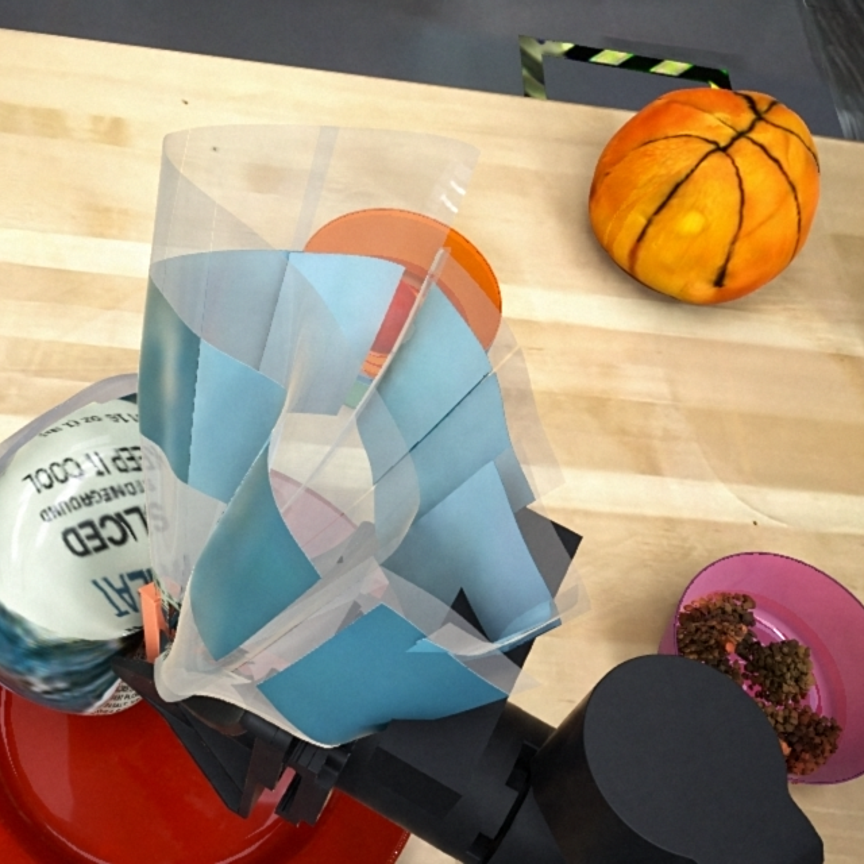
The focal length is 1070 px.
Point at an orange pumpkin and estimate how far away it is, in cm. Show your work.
Position in the image: (663, 191)
Endpoints: (591, 186), (818, 205)
Apparent span = sqrt((818 - 591)**2 + (205 - 186)**2) = 228 px
Physical span ~ 13.3 cm
Depth = focal length * physical span / apparent span = 1070 * 13.3 / 228 = 62.4 cm
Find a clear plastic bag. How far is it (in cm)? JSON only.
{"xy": [353, 475], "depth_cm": 24.6}
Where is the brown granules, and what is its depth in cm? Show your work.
Position in the image: (779, 674)
Endpoints: (776, 642), (779, 705)
Apparent span = sqrt((779 - 776)**2 + (705 - 642)**2) = 63 px
Physical span ~ 3.2 cm
Depth = focal length * physical span / apparent span = 1070 * 3.2 / 63 = 54.3 cm
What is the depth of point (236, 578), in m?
0.28
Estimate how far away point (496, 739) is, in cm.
35.7
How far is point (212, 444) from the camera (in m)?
0.32
